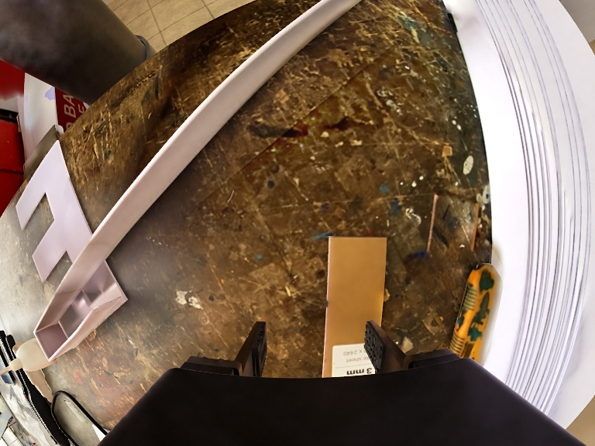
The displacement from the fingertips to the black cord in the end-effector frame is 28.3 centimeters to the left, 21.6 centimeters down and 3.2 centimeters forward.
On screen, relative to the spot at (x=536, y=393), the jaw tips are higher.
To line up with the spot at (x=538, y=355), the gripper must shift right.
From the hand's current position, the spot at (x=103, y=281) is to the left.
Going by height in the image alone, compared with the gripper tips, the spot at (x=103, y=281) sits higher.
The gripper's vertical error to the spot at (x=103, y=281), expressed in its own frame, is 2.0 centimeters up.
